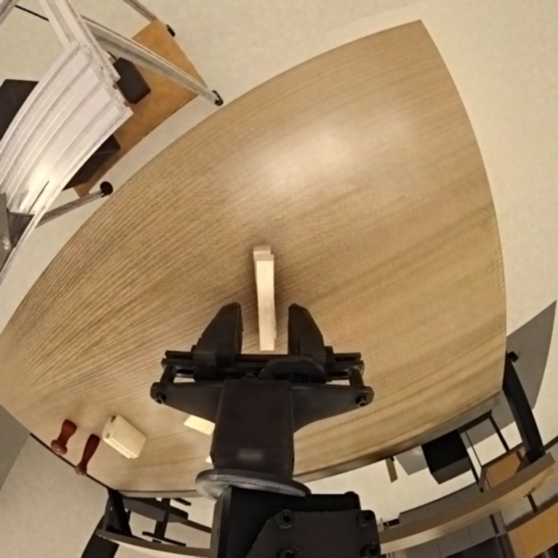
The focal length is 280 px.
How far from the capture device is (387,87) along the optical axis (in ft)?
0.435

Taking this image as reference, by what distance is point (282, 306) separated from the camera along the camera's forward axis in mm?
203

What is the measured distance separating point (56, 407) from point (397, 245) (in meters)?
0.473

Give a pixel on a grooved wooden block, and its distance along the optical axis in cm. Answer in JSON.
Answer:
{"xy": [134, 437], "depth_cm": 28.2}

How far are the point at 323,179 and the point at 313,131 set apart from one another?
3.0cm

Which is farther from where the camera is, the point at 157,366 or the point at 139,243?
the point at 157,366

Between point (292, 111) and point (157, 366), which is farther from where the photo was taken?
point (157, 366)

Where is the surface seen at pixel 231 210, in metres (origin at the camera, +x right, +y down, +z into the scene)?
(-0.030, -0.043, 0.170)

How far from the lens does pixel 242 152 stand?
153 millimetres

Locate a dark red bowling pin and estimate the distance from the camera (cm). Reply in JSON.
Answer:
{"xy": [94, 442], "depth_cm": 30.4}

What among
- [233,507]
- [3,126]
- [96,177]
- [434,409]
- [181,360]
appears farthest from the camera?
[96,177]

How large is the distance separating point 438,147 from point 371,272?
99 millimetres

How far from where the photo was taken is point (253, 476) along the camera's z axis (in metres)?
0.067

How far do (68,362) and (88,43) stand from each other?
308 millimetres

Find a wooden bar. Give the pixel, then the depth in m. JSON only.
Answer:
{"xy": [267, 313], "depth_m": 0.180}

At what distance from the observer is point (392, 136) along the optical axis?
0.482ft

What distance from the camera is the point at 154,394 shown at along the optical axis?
0.371ft

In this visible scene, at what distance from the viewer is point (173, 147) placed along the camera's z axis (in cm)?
15.1

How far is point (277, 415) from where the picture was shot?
0.095 metres

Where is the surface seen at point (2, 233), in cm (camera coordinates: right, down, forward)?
(-25.0, -4.1, 16.4)
